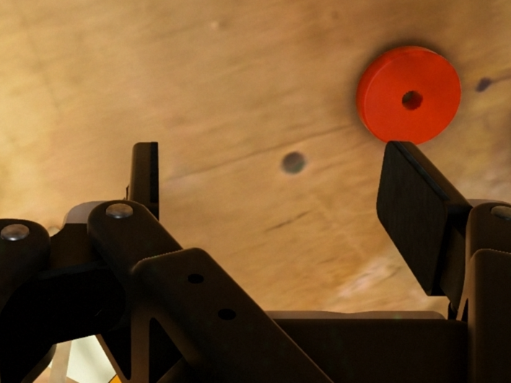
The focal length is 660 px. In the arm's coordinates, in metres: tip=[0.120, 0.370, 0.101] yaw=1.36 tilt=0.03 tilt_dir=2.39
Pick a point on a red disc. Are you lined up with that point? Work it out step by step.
Red disc: pixel (437, 97)
Spot straight below the gripper: (229, 82)
Gap right in the picture ≈ 0.077 m
Gap up in the picture ≈ -0.002 m
Picture right, in the arm's axes = (cos(yaw), sin(yaw)) = (cos(1.36), sin(1.36)) = (0.209, 0.978)
Picture up, in the arm's axes = (-sin(yaw), cos(yaw)) = (-0.978, 0.209)
Move = gap right · picture right + gap up · picture up = 0.077 · (0.209, 0.978) + (-0.002) · (-0.978, 0.209) = (0.018, 0.075) m
Target = tip + move = (0.120, 0.370) + (0.018, 0.075) = (0.138, 0.445) m
Length of the move = √(0.018² + 0.075²) = 0.077 m
Lined up (within 0.02 m)? 0.077 ≥ 0.02, so no
